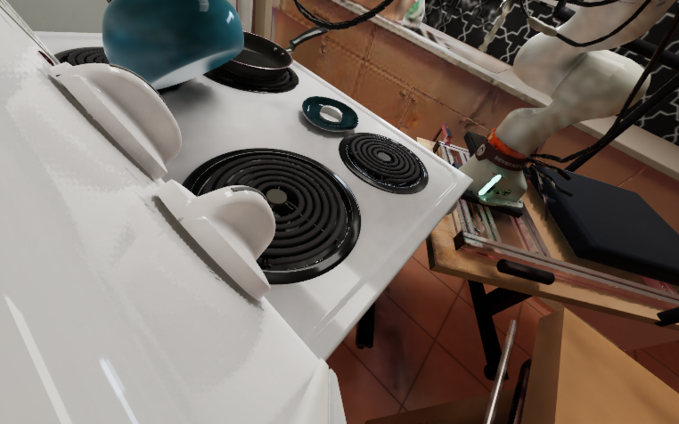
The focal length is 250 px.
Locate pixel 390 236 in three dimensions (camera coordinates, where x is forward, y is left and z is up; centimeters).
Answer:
(37.0, -7.7, -3.6)

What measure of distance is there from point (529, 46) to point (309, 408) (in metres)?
0.784

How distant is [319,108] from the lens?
568mm

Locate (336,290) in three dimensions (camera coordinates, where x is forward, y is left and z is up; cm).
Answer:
(28.8, 0.3, -9.2)

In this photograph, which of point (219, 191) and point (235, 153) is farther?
point (235, 153)

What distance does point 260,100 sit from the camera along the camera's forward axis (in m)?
0.527

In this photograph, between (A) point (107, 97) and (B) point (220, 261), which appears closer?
(B) point (220, 261)

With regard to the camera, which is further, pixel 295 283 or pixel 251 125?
pixel 251 125

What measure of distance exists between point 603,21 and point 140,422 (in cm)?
67.5

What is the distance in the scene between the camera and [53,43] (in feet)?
1.482

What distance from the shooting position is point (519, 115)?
61.7cm

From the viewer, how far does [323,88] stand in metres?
0.660

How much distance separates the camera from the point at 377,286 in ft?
0.988

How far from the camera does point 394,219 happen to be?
39.7cm

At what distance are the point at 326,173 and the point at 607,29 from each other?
1.711 ft

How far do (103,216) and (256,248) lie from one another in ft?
0.209

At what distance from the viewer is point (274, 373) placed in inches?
1.67
